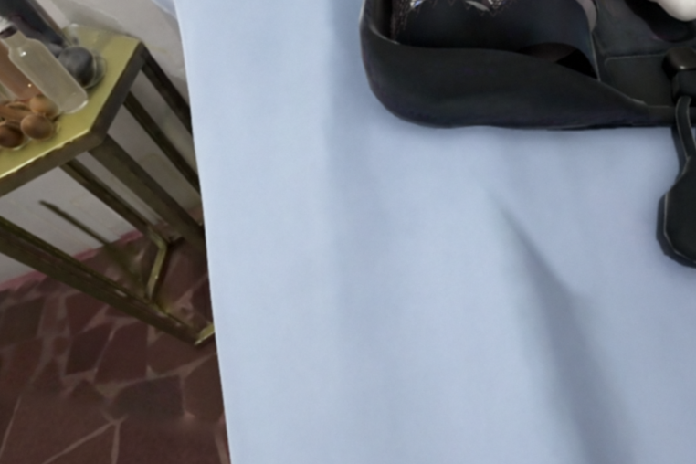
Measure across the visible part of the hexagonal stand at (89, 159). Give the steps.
Actual size ~ 35.4 cm
Edge pixels: (36, 270), (145, 44)
Size in pixels = sqrt((145 - 36)**2 + (270 - 44)**2) = 251 px
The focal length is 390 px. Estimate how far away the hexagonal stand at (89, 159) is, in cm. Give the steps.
Distance from the camera = focal length * actual size / size in pixels = 390 * 35.4 / 251 = 55.0 cm
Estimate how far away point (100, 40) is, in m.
0.608
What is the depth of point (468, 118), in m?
0.116
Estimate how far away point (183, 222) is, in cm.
63.5
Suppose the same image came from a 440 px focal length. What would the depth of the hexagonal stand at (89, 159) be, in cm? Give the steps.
Distance from the camera = focal length * actual size / size in pixels = 440 * 35.4 / 251 = 62.1 cm
